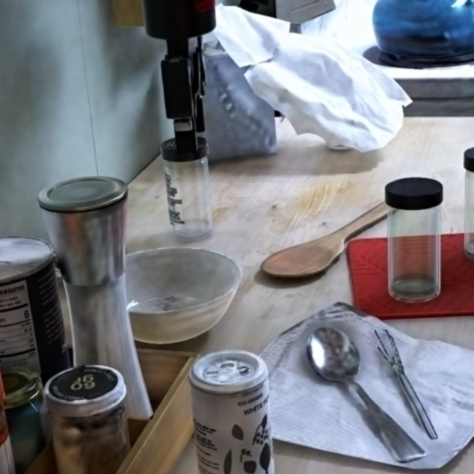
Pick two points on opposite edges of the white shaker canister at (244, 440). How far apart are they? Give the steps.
True span: about 5.0 cm
Edge pixels: (195, 444), (272, 439)
Span in the image = sqrt((272 - 195)^2 + (444 - 439)^2) = 77 px
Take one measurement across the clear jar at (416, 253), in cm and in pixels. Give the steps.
True span: about 4.7 cm
Edge pixels: (388, 253), (440, 253)
Span in the image = 440 - 388 = 52 px
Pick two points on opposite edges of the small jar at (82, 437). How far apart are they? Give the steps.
True span: about 5.1 cm
Edge pixels: (53, 443), (128, 428)
Span in the image = sqrt((128 - 53)^2 + (443 - 428)^2) = 76 px
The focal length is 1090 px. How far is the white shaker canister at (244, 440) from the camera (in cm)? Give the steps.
Distance from the camera = focal length * true span / span in the image = 1090 * 5.0 / 77 = 70.8 cm
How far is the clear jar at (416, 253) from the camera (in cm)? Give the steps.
Distance from the camera = focal length * true span / span in the image = 1090 * 4.7 / 52 = 98.5 cm
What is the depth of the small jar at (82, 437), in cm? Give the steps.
Distance from the camera = focal length * true span / span in the image = 1090 * 5.1 / 76 = 73.1 cm
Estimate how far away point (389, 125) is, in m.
1.383
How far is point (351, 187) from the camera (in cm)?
131.5
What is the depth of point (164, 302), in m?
1.037
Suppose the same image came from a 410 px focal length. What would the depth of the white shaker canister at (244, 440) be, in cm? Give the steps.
Distance from the camera = focal length * true span / span in the image = 410 * 5.0 / 77 = 26.6 cm
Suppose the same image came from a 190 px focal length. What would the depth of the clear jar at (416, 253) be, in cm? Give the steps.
Distance from the camera = focal length * true span / span in the image = 190 * 4.7 / 52 = 17.2 cm
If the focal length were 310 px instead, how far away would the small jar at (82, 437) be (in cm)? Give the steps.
Distance from the camera = focal length * true span / span in the image = 310 * 5.1 / 76 = 20.8 cm
